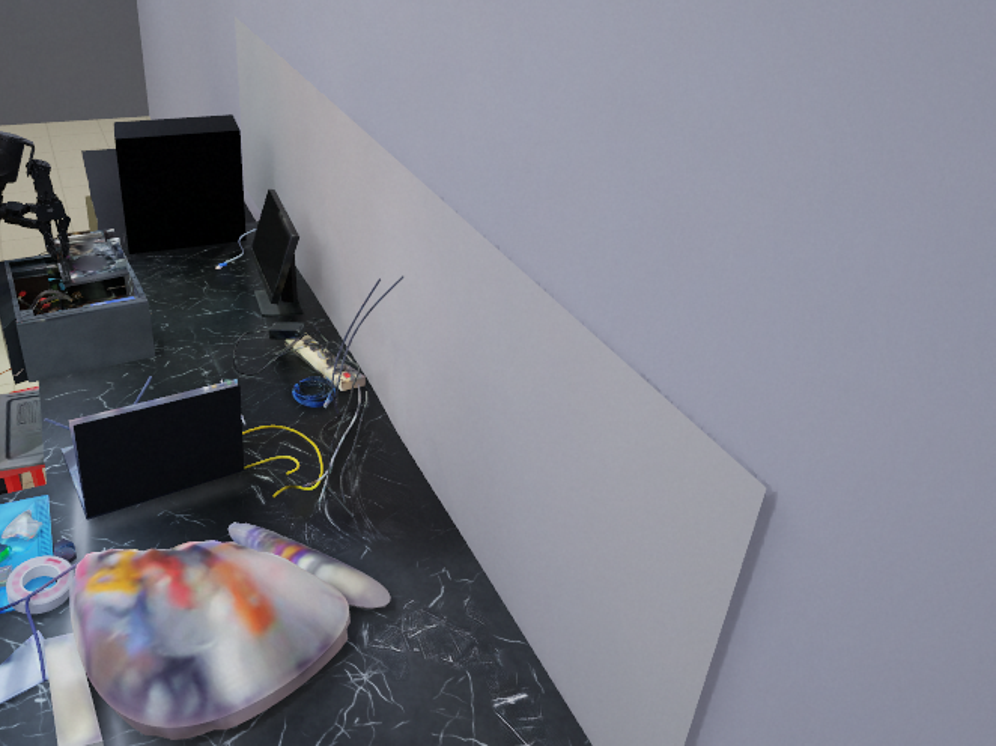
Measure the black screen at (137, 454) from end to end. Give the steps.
Physical size ≈ 42.2 cm
Edge pixels: (69, 472), (242, 429)
Size in the image = sqrt((242 - 69)^2 + (472 - 429)^2) = 178 px
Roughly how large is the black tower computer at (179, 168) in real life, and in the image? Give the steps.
Physical size ≈ 46.2 cm
Edge pixels: (175, 118), (187, 248)
Size in the image = sqrt((187 - 175)^2 + (248 - 118)^2) = 131 px
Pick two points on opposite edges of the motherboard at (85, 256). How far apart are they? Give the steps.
Physical size ≈ 18.6 cm
Edge pixels: (57, 262), (121, 249)
Size in the image = sqrt((121 - 57)^2 + (262 - 249)^2) = 65 px
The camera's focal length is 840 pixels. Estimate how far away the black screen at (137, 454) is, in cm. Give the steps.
Depth = focal length * physical size / size in the image = 840 * 42.2 / 178 = 199.1 cm
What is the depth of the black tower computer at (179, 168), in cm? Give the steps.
Depth = focal length * physical size / size in the image = 840 * 46.2 / 131 = 296.2 cm
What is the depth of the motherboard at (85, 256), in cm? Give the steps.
Depth = focal length * physical size / size in the image = 840 * 18.6 / 65 = 240.4 cm
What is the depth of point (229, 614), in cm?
153.2
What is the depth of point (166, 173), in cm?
292.6
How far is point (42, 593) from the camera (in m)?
1.612
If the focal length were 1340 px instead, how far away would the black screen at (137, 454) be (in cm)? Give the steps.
Depth = focal length * physical size / size in the image = 1340 * 42.2 / 178 = 317.7 cm
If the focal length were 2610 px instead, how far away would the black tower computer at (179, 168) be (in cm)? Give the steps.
Depth = focal length * physical size / size in the image = 2610 * 46.2 / 131 = 920.5 cm
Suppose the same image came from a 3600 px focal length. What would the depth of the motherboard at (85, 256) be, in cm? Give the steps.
Depth = focal length * physical size / size in the image = 3600 * 18.6 / 65 = 1030.2 cm
